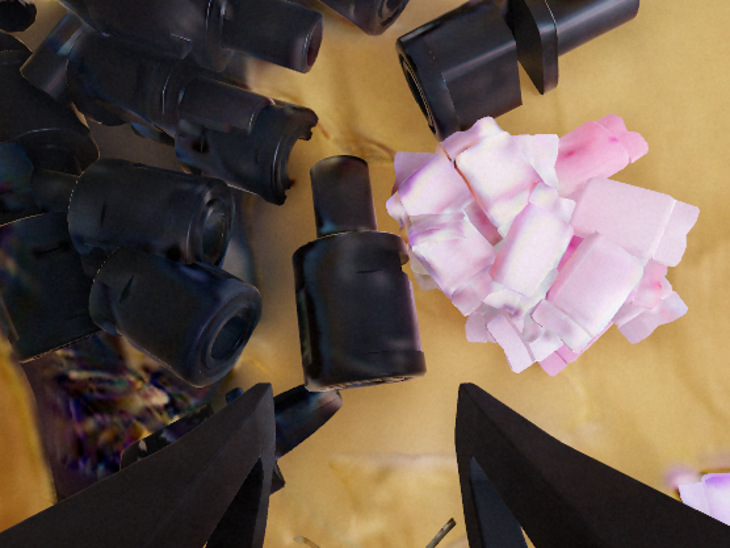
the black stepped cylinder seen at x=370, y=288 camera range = 116 mm
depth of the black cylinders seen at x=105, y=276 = 127 mm
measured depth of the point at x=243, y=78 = 160 mm
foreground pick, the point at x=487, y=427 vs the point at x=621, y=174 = The point at x=487, y=427
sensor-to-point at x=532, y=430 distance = 79 mm
